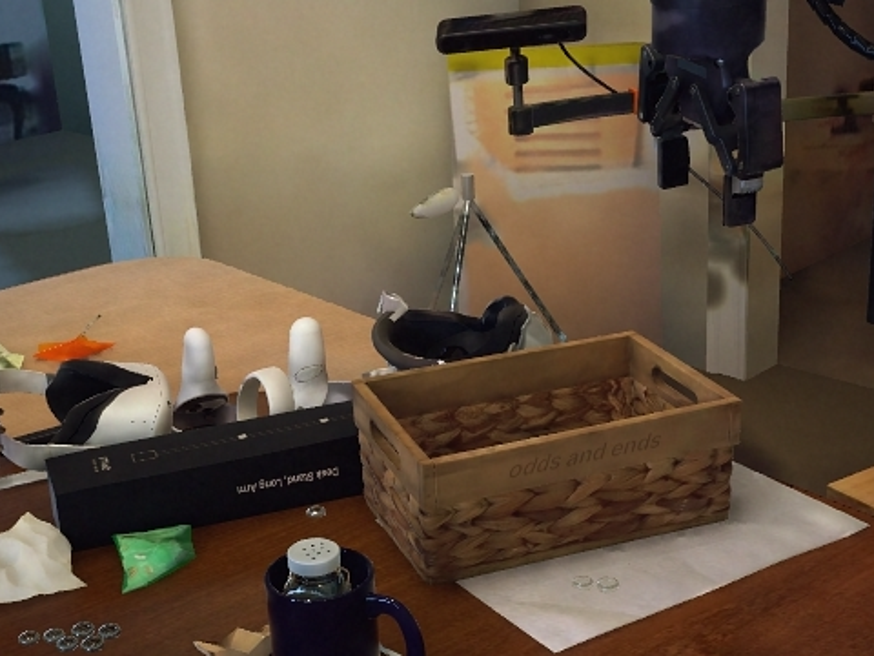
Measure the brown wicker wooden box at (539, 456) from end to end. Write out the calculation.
Actual span ≈ 34.5 cm
Edge pixels: (364, 488), (740, 420)
Span in the image = √((740 − 364)² + (488 − 420)²) = 382 px
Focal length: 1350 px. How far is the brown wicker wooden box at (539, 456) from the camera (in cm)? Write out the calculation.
Depth = focal length × actual span ÷ span in the image = 1350 × 34.5 ÷ 382 = 121.9 cm
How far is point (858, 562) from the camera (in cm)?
115.0
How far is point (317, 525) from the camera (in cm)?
128.2
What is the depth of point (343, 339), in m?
1.758
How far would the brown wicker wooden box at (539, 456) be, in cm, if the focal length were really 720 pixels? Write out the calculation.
Depth = focal length × actual span ÷ span in the image = 720 × 34.5 ÷ 382 = 65.0 cm
